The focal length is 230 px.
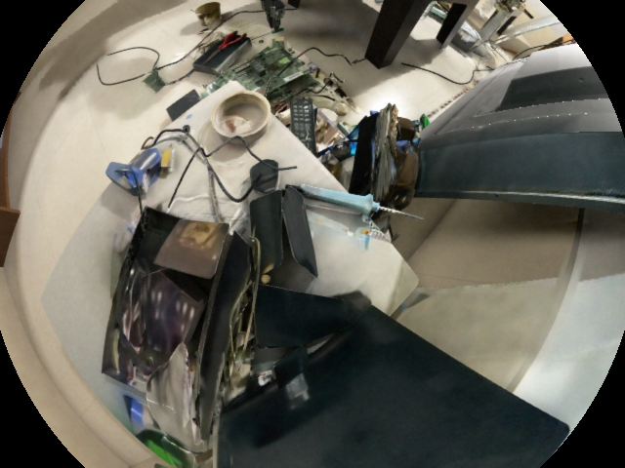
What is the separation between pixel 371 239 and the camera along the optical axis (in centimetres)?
31.7

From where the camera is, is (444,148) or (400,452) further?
(444,148)

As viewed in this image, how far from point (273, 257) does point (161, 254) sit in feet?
0.445

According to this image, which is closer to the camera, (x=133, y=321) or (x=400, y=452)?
(x=400, y=452)

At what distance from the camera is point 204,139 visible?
0.976ft

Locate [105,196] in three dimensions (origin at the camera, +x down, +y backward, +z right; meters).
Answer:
(-0.064, -0.265, -0.351)

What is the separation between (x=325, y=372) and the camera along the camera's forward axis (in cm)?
22.2

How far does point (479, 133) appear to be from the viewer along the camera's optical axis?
260 mm

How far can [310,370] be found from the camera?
24.1cm

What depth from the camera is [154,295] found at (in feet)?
0.694

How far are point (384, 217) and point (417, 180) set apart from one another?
9.2 cm

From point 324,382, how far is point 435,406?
0.126 meters

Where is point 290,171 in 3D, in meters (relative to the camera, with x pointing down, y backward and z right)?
(-0.089, -0.310, -0.031)

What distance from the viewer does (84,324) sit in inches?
9.22

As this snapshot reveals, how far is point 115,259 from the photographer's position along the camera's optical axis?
0.853 ft

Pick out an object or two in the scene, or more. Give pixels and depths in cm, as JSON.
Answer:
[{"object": "cream tape roll", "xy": [263, 126], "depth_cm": 28.6}, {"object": "light blue rod", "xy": [312, 191], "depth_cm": 29.5}, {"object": "dark open box", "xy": [176, 279], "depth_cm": 23.4}]

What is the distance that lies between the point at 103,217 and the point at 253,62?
49.4 cm

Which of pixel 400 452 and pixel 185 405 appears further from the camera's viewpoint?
pixel 185 405
